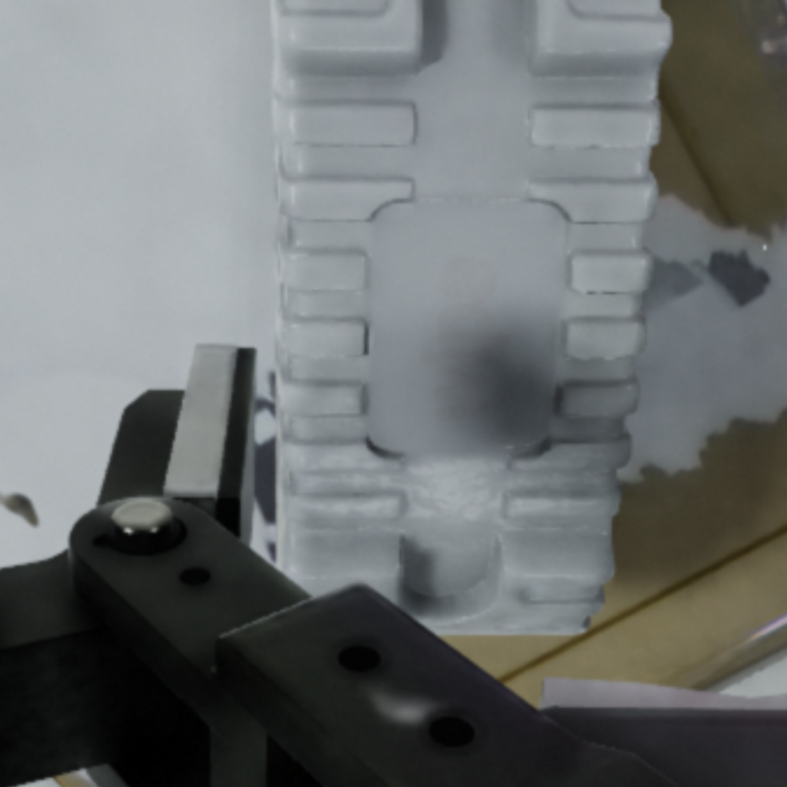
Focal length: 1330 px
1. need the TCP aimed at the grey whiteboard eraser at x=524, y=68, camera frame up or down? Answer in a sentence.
In the wrist camera frame, the gripper points at the grey whiteboard eraser by going up.
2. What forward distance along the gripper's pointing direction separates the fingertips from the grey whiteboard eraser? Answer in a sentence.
Projected onto the approach axis, the distance from the fingertips to the grey whiteboard eraser comes to 0.033 m.
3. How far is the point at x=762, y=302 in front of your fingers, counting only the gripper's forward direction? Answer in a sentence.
The point at x=762, y=302 lies ahead of the gripper tips, along the gripper axis, by 0.081 m.
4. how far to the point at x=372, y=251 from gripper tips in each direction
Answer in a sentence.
The three-part move needed to put the fingertips on the point at x=372, y=251 is 0.025 m to the left, 0.009 m up and 0.027 m forward.
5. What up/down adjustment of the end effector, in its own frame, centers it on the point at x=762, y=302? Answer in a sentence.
The TCP, moving up or down in the gripper's frame to center on the point at x=762, y=302, needs to go 0.021 m down.
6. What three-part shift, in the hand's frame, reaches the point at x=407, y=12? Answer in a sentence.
The gripper-frame move from the fingertips to the point at x=407, y=12 is 0.020 m to the left, 0.043 m up and 0.030 m forward.
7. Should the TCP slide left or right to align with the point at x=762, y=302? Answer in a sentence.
The lateral correction needed for the point at x=762, y=302 is to the right.
